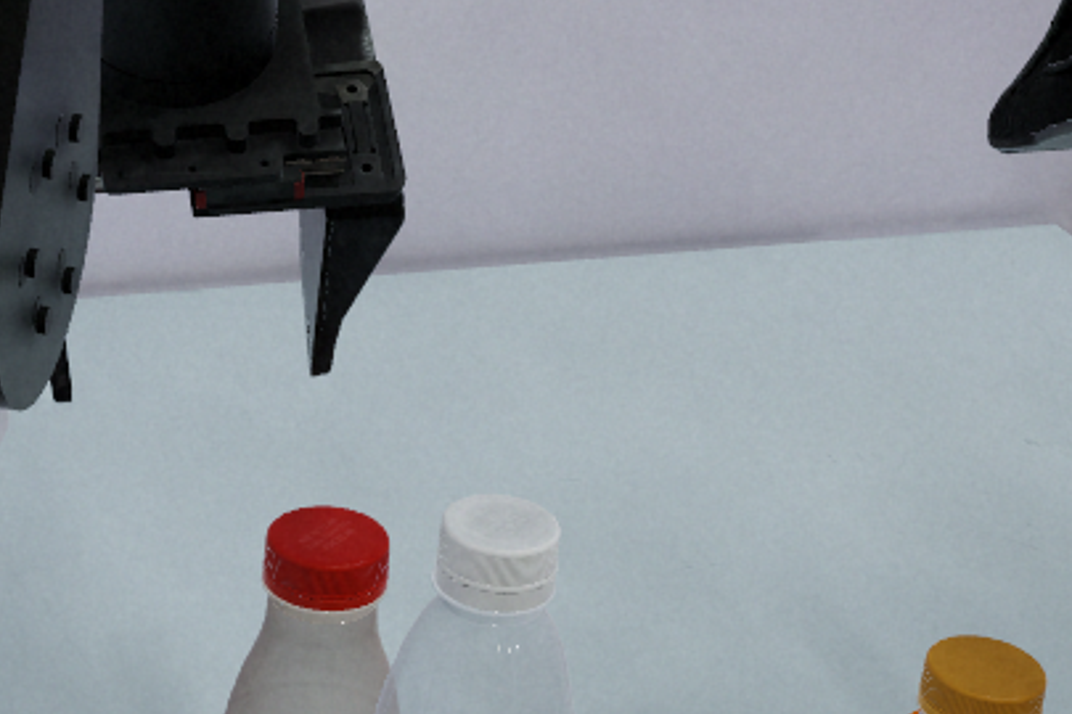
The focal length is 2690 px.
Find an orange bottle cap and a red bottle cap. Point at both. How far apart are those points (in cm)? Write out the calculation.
Orange bottle cap: at (954, 665), depth: about 86.6 cm
Red bottle cap: at (342, 540), depth: about 84.9 cm
Offset across the image: about 20.1 cm
Depth offset = 86.6 - 84.9 = 1.7 cm
Total distance = sqrt(offset across the image^2 + depth offset^2) = sqrt(20.1^2 + 1.7^2) = 20.2 cm
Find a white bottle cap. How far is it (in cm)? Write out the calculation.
Pixel: (485, 575)
Opposite edges: (436, 545), (558, 560)
Apparent size = sqrt((558 - 436)^2 + (560 - 545)^2) = 123 px
Physical size: about 3.2 cm
Depth = focal length * physical size / apparent size = 2690 * 3.2 / 123 = 70.0 cm
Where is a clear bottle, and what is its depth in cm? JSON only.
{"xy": [480, 683], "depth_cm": 70.2}
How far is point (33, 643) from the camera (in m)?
1.05
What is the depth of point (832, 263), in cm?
148.3
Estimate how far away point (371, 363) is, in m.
1.31
